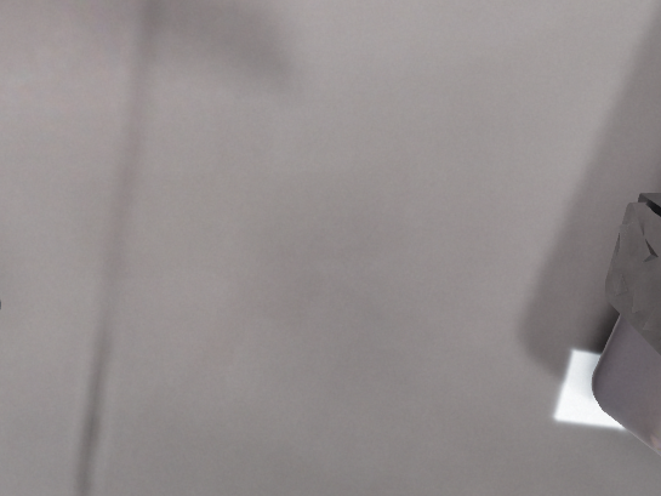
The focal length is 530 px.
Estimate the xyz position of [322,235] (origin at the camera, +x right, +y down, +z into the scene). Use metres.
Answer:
(-0.002, -0.003, 0.129)

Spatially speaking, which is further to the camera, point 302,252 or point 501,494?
point 501,494

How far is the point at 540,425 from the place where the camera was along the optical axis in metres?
0.148

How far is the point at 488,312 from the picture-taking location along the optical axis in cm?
13.9

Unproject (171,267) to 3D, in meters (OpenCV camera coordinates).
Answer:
(-0.037, 0.004, 0.125)

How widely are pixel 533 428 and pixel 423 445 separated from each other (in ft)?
0.100

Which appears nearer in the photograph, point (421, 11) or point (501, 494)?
point (421, 11)

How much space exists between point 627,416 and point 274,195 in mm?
100

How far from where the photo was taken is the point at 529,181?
5.26 inches

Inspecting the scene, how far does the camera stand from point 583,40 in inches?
5.06

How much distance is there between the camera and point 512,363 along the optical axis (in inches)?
5.64

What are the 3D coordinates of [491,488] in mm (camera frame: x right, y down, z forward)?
(44, 66, 150)

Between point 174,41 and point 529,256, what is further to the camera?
point 529,256

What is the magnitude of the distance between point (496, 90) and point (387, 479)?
104 mm

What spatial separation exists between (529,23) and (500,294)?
0.066 m

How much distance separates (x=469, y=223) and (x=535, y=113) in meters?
0.031

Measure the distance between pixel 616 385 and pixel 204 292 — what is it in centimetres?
10.4

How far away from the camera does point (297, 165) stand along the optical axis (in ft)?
0.408

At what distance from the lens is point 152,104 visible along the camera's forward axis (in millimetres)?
117

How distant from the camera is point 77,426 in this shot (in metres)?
0.129

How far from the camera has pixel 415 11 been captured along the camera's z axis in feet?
0.398
